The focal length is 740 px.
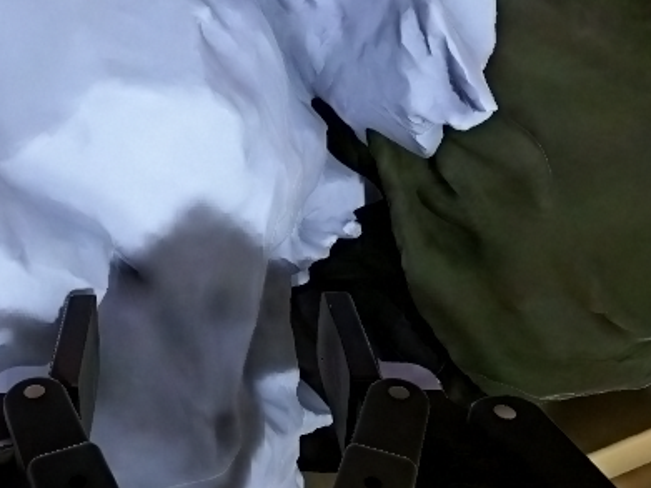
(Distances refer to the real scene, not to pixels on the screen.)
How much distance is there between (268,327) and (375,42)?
109 mm

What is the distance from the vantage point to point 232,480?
0.238 meters

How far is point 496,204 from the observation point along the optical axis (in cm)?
27.3

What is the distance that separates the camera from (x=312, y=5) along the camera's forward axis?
10.62 inches

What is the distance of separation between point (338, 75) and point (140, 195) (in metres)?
0.100

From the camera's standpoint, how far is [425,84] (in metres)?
0.240

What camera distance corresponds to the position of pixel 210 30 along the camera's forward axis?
0.742 feet

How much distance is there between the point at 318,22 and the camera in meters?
0.272

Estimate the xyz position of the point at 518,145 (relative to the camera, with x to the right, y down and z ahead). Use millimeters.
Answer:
(61, -33, 259)

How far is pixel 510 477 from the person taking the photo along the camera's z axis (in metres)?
0.149

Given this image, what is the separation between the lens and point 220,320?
233mm

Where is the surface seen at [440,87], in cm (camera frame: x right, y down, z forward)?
(3.4, -4.9, 24.0)

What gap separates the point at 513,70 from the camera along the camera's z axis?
0.866 ft

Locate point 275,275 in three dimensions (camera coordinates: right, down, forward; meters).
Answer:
(-0.020, 0.011, 0.272)
